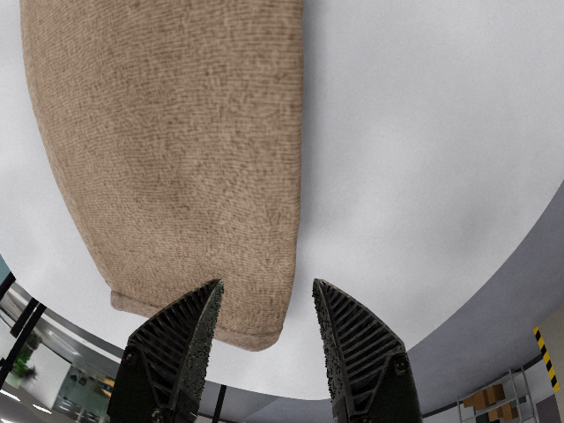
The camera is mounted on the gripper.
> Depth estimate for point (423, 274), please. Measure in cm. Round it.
14
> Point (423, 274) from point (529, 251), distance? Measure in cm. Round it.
171
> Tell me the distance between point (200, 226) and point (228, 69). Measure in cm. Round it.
8
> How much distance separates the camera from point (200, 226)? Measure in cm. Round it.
13
